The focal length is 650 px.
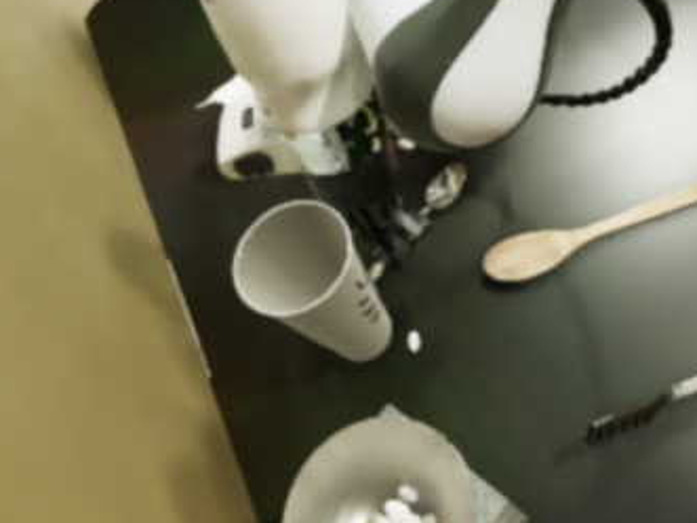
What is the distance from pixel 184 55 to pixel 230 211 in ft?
0.949

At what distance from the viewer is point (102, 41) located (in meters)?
1.013

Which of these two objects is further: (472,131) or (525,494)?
(525,494)

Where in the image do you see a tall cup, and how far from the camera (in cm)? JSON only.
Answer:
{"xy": [314, 273], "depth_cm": 60.0}

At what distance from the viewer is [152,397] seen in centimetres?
55.4

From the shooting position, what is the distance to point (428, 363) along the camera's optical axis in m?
0.607

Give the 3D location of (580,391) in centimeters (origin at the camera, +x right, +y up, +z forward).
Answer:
(20.2, -11.3, 54.6)

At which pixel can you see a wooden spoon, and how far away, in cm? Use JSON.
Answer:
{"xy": [538, 260], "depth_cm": 60.6}

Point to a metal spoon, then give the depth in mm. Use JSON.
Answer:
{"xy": [449, 176], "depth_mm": 686}

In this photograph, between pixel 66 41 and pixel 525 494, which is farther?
pixel 66 41

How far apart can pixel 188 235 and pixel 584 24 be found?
0.517 m

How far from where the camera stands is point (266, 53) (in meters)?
0.392

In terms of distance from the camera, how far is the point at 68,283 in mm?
538

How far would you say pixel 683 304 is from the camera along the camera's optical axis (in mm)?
546

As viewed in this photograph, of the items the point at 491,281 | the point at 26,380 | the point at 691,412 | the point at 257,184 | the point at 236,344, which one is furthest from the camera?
the point at 257,184

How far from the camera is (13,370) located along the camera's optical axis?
0.417 m

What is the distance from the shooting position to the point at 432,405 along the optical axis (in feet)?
1.927

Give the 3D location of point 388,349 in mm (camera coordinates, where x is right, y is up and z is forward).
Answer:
(39, -85, 628)

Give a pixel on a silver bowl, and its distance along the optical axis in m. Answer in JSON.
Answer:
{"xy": [373, 454], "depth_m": 0.442}

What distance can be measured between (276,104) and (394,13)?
0.385 ft

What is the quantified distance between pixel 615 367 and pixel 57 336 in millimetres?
442
